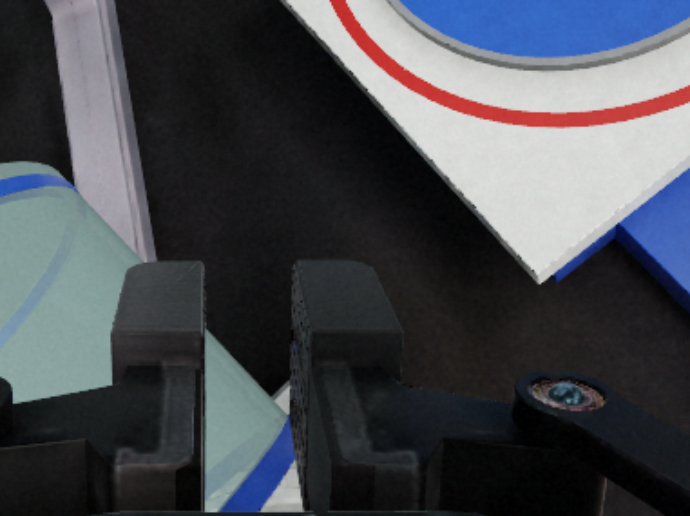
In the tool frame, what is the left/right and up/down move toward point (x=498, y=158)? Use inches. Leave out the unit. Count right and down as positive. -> (2.6, 0.5)
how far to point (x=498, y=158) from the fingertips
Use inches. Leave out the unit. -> 6.1
